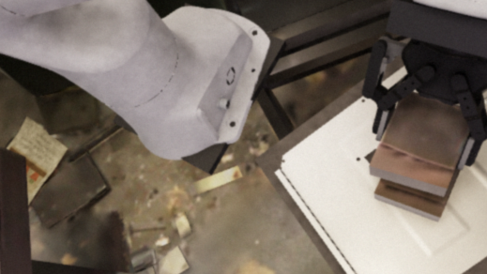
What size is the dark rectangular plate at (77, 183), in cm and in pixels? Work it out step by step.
Actual size ≈ 22.4 cm
Edge pixels: (35, 211), (98, 170)
Size in pixels = √((98 - 35)² + (211 - 170)²) = 75 px
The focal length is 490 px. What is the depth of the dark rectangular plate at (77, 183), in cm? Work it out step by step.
Depth = focal length · actual size / size in pixels = 490 · 22.4 / 75 = 146.3 cm
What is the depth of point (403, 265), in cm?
56.1
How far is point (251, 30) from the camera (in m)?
0.664
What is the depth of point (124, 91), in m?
0.486
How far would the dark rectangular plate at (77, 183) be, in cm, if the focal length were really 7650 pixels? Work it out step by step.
Depth = focal length · actual size / size in pixels = 7650 · 22.4 / 75 = 2284.8 cm
